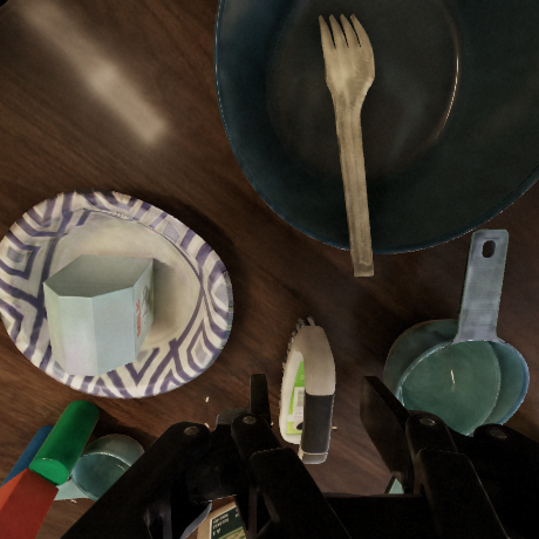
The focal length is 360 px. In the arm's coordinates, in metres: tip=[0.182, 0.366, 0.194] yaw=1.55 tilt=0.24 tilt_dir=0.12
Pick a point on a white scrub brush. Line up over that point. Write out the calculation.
White scrub brush: pixel (311, 380)
Going straight down, the gripper lands at: (282, 289)
Gap right in the picture: about 0.013 m
Gap up in the picture: about -0.037 m
Picture right, in the arm's axes = (cos(yaw), sin(yaw)) = (cos(1.55), sin(1.55)) = (0.021, 1.000)
Picture up, in the arm's axes = (-sin(yaw), cos(yaw)) = (-1.000, 0.021)
Move = gap right * picture right + gap up * picture up = 0.013 * (0.021, 1.000) + (-0.037) * (-1.000, 0.021) = (0.037, 0.012) m
New position = tip + move = (0.182, 0.366) + (0.037, 0.012) = (0.219, 0.378) m
Length of the move = sqrt(0.037^2 + 0.012^2) = 0.039 m
Lined up to begin with (within 0.02 m)? 0.039 >= 0.02, so no
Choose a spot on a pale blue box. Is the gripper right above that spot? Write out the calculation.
Pale blue box: pixel (109, 314)
Going straight down, the gripper lands at: (282, 289)
Gap right in the picture: about -0.106 m
Gap up in the picture: about 0.015 m (measured in the arm's xy plane; from this camera angle, the point appears below the landing spot)
Picture right, in the arm's axes = (cos(yaw), sin(yaw)) = (cos(1.55), sin(1.55)) = (0.021, 1.000)
Picture up, in the arm's axes = (-sin(yaw), cos(yaw)) = (-1.000, 0.021)
Move = gap right * picture right + gap up * picture up = -0.106 * (0.021, 1.000) + 0.015 * (-1.000, 0.021) = (-0.017, -0.106) m
New position = tip + move = (0.182, 0.366) + (-0.017, -0.106) = (0.165, 0.260) m
Length of the move = sqrt((-0.017)^2 + (-0.106)^2) = 0.107 m
Lined up (within 0.02 m)? 0.107 >= 0.02, so no
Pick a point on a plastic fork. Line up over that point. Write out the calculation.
Plastic fork: pixel (350, 77)
Going straight down, the gripper lands at: (282, 289)
Gap right in the picture: about 0.026 m
Gap up in the picture: about 0.137 m
Picture right, in the arm's axes = (cos(yaw), sin(yaw)) = (cos(1.55), sin(1.55)) = (0.021, 1.000)
Picture up, in the arm's axes = (-sin(yaw), cos(yaw)) = (-1.000, 0.021)
Move = gap right * picture right + gap up * picture up = 0.026 * (0.021, 1.000) + 0.137 * (-1.000, 0.021) = (-0.136, 0.029) m
New position = tip + move = (0.182, 0.366) + (-0.136, 0.029) = (0.046, 0.395) m
Length of the move = sqrt((-0.136)^2 + 0.029^2) = 0.139 m
Lined up to begin with (within 0.02 m)? 0.139 >= 0.02, so no
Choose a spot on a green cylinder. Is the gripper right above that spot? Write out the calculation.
Green cylinder: pixel (61, 455)
Going straight down, the gripper lands at: (282, 289)
Gap right in the picture: about -0.162 m
Gap up in the picture: about -0.104 m
Picture right, in the arm's axes = (cos(yaw), sin(yaw)) = (cos(1.55), sin(1.55)) = (0.021, 1.000)
Picture up, in the arm's axes = (-sin(yaw), cos(yaw)) = (-1.000, 0.021)
Move = gap right * picture right + gap up * picture up = -0.162 * (0.021, 1.000) + (-0.104) * (-1.000, 0.021) = (0.101, -0.164) m
New position = tip + move = (0.182, 0.366) + (0.101, -0.164) = (0.283, 0.202) m
Length of the move = sqrt(0.101^2 + (-0.164)^2) = 0.193 m
Lined up (within 0.02 m)? 0.193 >= 0.02, so no
